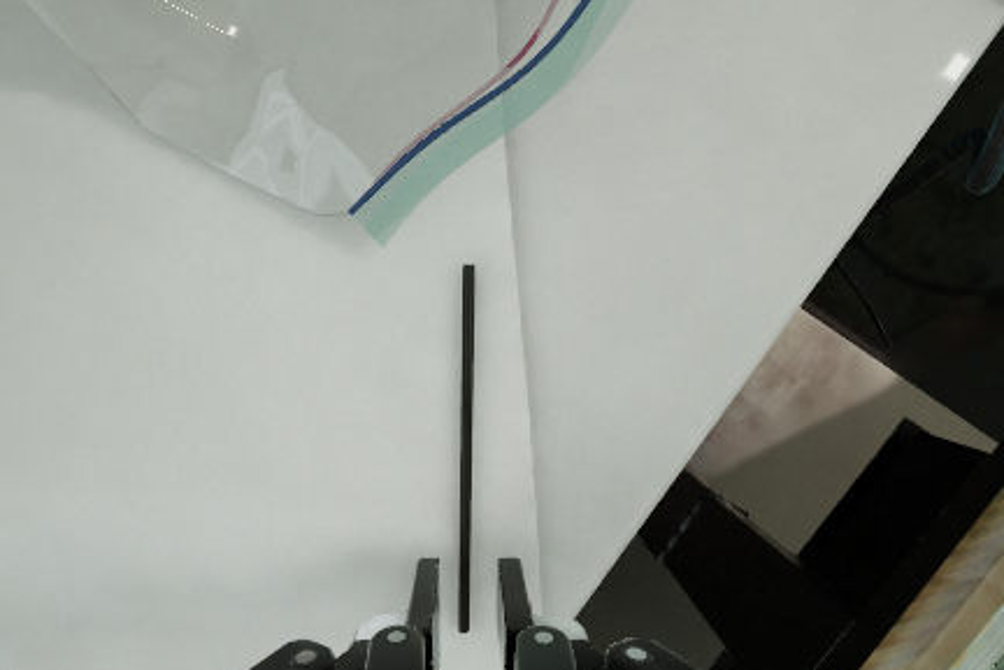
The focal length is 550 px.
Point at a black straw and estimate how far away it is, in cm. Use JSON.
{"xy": [465, 296], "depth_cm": 16.4}
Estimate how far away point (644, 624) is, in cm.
116.0
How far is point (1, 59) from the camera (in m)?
0.153
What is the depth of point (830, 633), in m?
0.393
